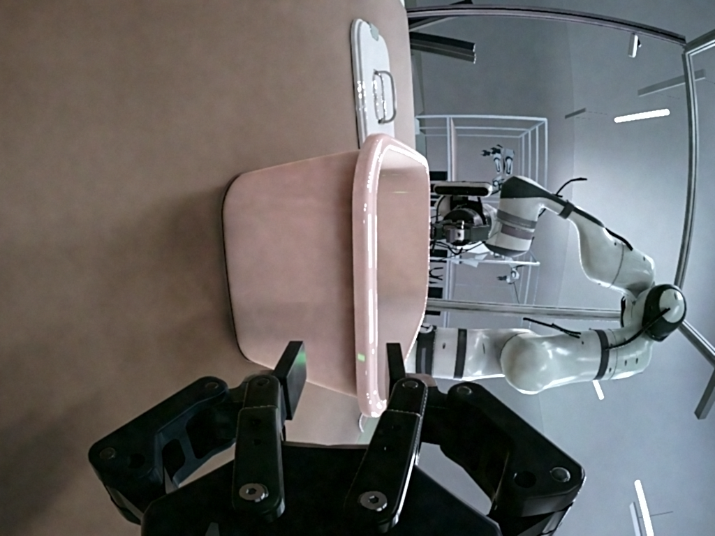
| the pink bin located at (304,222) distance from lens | 9.2 inches |
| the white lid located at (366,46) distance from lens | 21.5 inches |
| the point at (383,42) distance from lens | 25.9 inches |
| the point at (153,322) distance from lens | 8.1 inches |
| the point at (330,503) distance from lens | 2.5 inches |
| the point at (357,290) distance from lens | 8.3 inches |
